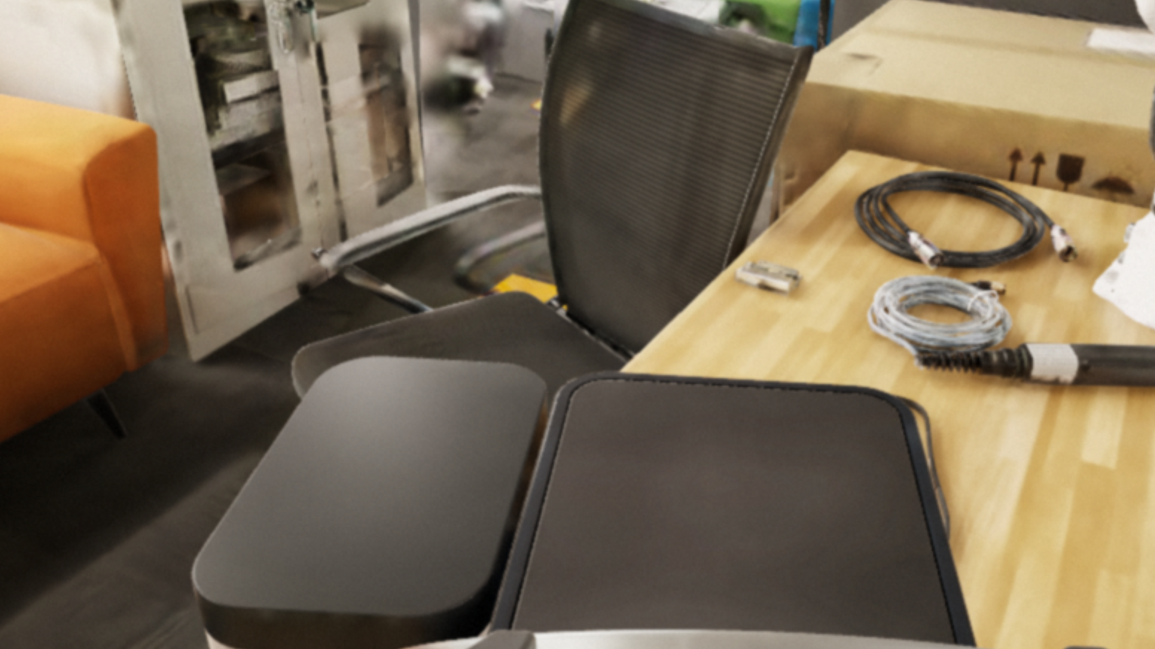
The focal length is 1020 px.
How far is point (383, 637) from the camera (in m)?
0.253
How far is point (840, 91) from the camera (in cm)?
151.6
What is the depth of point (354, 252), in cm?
141.2
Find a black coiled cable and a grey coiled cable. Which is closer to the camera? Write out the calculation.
Black coiled cable: pixel (933, 259), depth ≈ 115.5 cm
Grey coiled cable: pixel (925, 332), depth ≈ 97.5 cm
Compare the depths: 97.5 < 115.5
Closer to the camera: grey coiled cable
